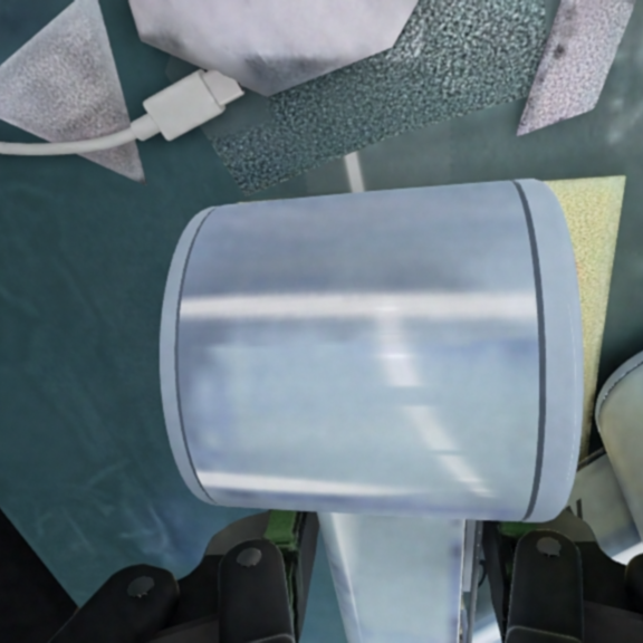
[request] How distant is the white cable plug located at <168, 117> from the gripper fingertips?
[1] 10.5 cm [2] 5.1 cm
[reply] 1
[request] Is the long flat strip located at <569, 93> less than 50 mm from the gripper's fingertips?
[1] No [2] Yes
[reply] 1
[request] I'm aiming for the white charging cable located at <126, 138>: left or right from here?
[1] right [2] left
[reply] 2
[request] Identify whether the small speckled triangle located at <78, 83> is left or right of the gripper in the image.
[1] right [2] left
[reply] 2
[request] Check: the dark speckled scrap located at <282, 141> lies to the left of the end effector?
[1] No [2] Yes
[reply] 2
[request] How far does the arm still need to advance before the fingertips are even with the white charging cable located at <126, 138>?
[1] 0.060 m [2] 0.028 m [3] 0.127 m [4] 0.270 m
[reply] 2
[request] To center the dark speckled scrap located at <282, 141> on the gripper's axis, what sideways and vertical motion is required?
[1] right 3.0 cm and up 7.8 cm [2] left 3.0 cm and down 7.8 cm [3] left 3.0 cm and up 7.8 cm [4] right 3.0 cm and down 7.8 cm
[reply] 3
